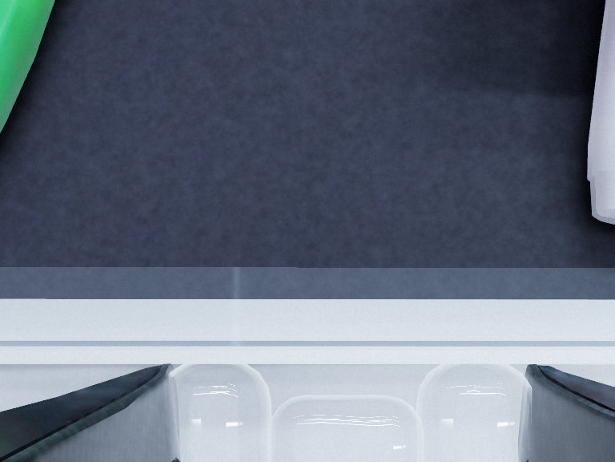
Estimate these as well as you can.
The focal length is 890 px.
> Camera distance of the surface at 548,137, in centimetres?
14 cm
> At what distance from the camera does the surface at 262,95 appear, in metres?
0.14 m
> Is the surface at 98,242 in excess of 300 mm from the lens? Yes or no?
no
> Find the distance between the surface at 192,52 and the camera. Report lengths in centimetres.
15 cm
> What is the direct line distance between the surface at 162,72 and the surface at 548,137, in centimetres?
6 cm
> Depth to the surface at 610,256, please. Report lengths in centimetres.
14 cm
